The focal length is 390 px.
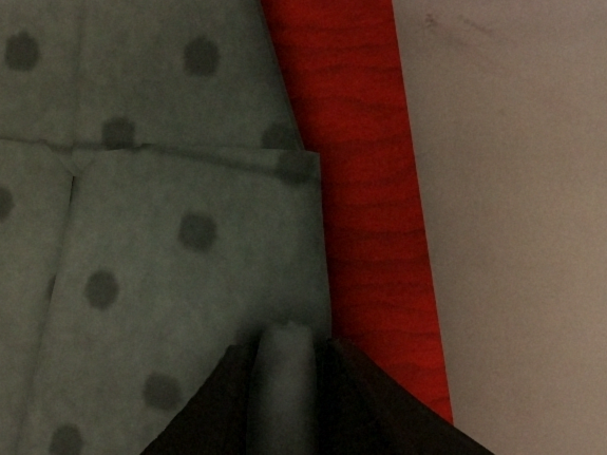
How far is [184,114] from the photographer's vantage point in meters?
0.08

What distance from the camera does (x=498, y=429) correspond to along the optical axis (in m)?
0.17

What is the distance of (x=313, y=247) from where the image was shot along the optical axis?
0.08 metres

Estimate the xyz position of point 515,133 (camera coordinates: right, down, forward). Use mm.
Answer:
(88, -39, 170)

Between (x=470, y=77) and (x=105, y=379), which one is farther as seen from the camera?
(x=470, y=77)

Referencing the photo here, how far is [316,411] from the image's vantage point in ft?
0.24

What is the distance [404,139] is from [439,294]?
0.10 m

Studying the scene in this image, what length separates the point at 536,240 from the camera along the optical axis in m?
0.17

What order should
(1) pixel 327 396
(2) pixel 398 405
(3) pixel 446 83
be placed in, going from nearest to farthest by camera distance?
(2) pixel 398 405, (1) pixel 327 396, (3) pixel 446 83

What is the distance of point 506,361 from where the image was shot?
17.2 cm

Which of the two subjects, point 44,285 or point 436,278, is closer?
point 44,285

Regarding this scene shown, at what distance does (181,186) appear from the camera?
0.270 feet

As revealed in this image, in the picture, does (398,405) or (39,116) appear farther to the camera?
(39,116)

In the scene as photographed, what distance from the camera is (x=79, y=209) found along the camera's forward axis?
8.4cm

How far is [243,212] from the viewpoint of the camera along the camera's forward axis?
82mm

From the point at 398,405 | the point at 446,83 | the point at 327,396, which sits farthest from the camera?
the point at 446,83

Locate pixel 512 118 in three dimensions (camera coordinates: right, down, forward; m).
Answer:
(0.087, -0.046, 0.170)

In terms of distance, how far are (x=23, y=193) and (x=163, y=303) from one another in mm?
41

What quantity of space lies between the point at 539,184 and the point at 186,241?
15.4cm

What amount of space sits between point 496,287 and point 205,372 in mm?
137

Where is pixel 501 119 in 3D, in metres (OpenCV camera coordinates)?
(0.082, -0.045, 0.169)

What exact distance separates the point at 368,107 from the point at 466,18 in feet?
0.37

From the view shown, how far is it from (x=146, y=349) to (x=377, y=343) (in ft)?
0.17
